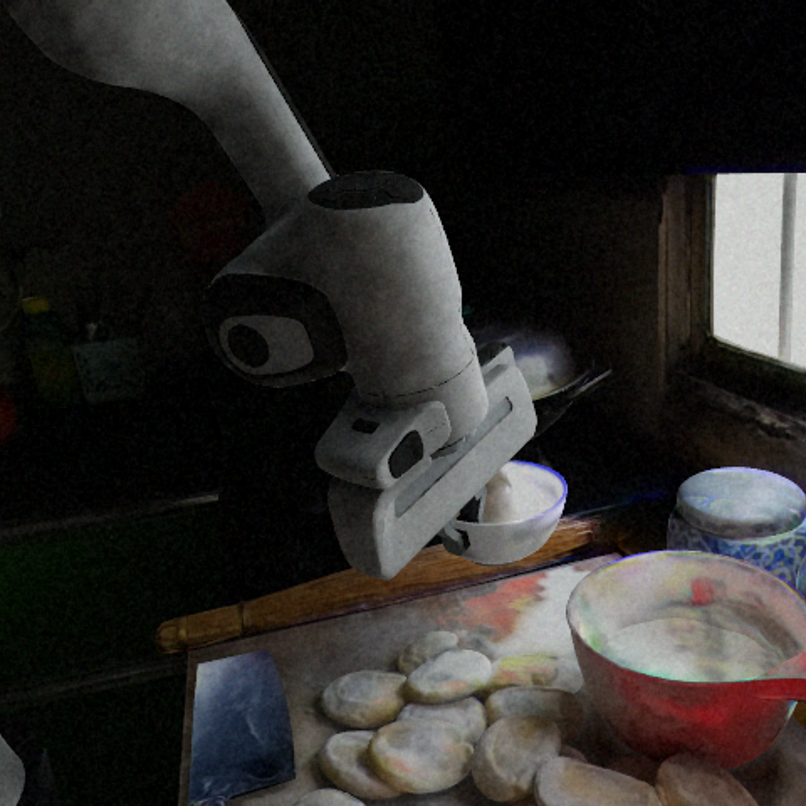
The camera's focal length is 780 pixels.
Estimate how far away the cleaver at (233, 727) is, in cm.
65.1
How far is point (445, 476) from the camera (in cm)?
56.4
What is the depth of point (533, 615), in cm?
73.0
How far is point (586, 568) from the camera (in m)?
0.80
